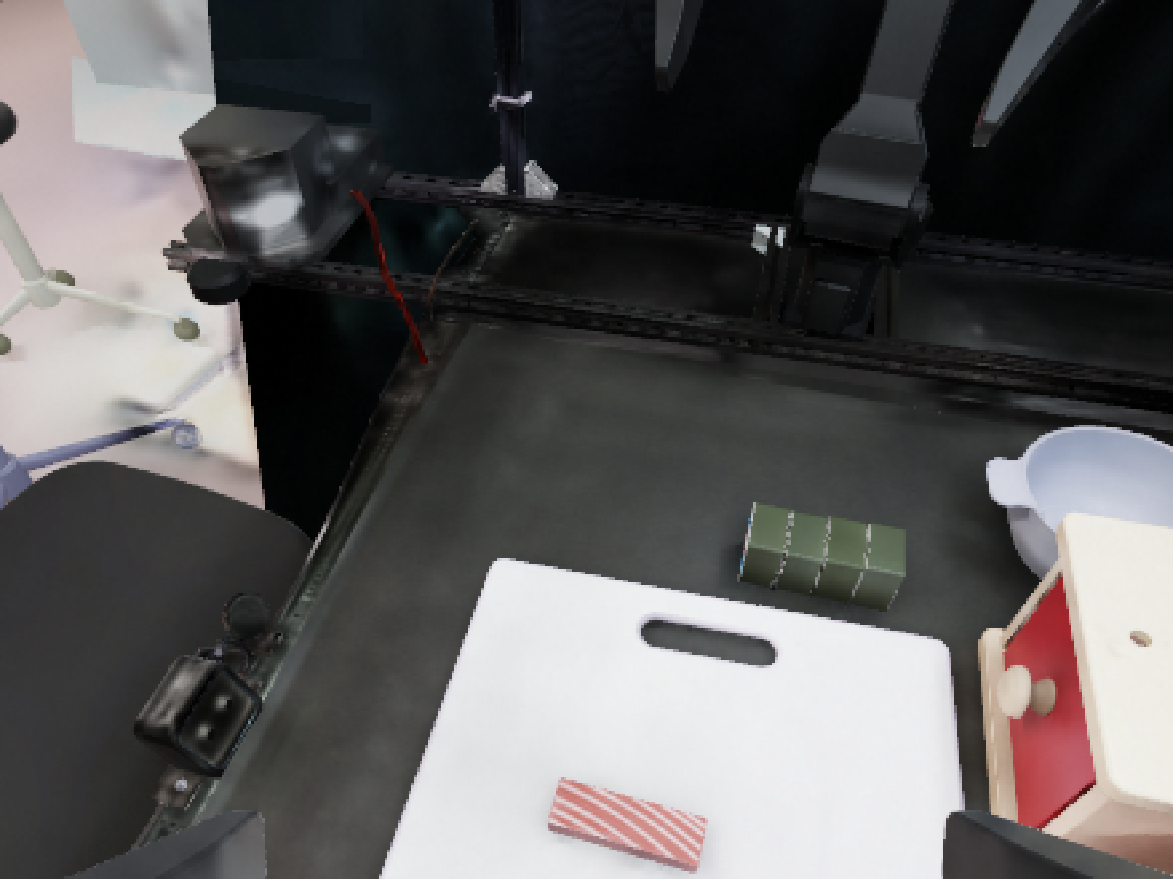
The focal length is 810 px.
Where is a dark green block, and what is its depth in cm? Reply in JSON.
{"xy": [834, 567], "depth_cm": 47.6}
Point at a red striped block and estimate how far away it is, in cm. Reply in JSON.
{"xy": [626, 813], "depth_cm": 40.1}
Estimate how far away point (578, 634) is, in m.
0.481
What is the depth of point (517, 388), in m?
0.637
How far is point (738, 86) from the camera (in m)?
0.704
